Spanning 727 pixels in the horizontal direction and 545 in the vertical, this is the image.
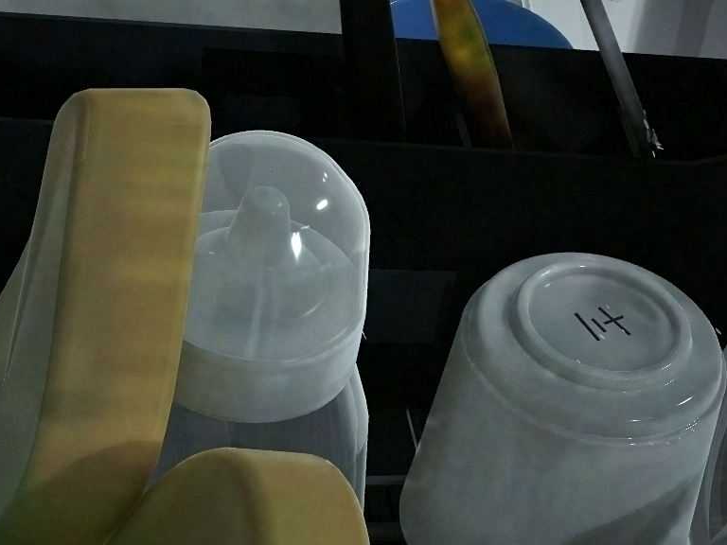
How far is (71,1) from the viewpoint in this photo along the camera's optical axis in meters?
1.446

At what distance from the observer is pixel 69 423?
0.978 meters

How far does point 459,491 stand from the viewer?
1122mm

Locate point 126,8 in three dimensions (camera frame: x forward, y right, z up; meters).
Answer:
(1.448, -0.088, 0.098)

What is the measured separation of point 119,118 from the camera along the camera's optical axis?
1002 mm

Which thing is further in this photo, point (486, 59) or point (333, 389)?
point (486, 59)

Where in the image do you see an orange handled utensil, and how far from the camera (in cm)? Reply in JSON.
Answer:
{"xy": [465, 30], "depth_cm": 114.2}

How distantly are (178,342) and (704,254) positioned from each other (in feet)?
0.803

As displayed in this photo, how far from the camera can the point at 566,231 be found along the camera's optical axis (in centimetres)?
115.7

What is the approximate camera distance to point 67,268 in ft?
3.223

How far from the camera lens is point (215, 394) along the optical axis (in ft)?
3.409

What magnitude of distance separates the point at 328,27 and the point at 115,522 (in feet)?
1.599

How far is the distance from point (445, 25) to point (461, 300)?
86mm

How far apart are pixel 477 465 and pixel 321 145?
0.102 metres

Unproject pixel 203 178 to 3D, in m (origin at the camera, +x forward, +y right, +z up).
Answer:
(1.000, -0.041, 0.024)

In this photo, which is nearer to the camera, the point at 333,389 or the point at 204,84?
the point at 333,389

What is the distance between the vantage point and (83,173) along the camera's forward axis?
99.0 centimetres

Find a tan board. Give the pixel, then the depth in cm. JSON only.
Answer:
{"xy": [42, 413], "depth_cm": 97.8}
